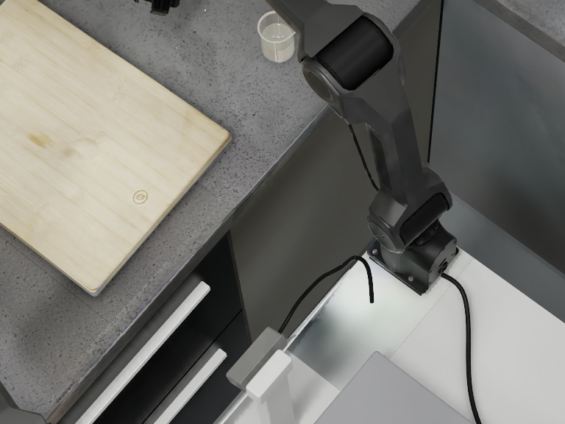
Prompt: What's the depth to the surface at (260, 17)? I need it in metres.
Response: 2.11

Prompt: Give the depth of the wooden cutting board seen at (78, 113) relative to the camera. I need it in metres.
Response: 2.04

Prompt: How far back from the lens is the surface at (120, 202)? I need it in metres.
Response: 1.99

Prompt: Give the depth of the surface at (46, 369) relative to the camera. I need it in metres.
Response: 1.92

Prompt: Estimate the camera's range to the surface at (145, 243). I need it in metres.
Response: 1.98

